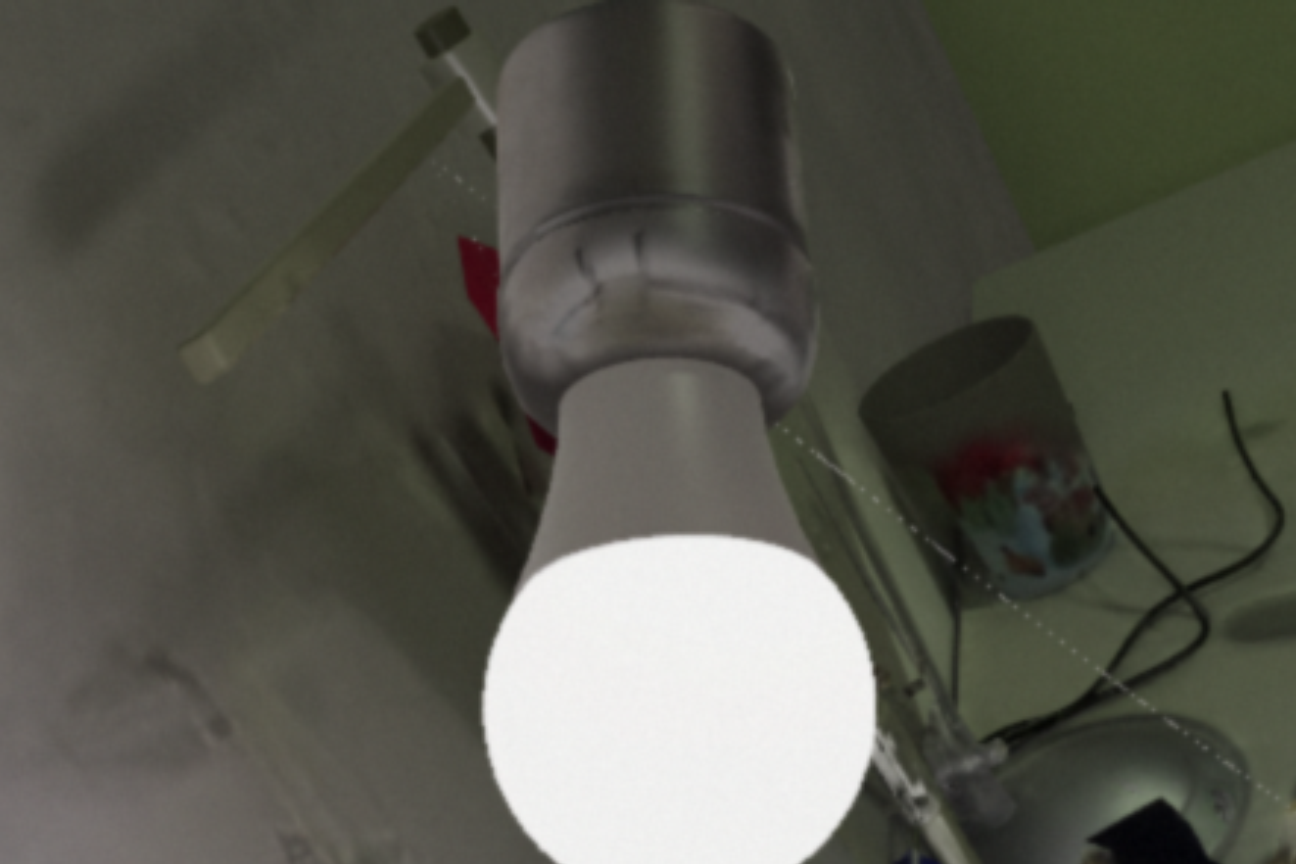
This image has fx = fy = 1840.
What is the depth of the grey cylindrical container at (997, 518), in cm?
146.1
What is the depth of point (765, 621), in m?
0.262
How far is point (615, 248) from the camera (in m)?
0.286
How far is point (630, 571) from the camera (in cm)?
26.4
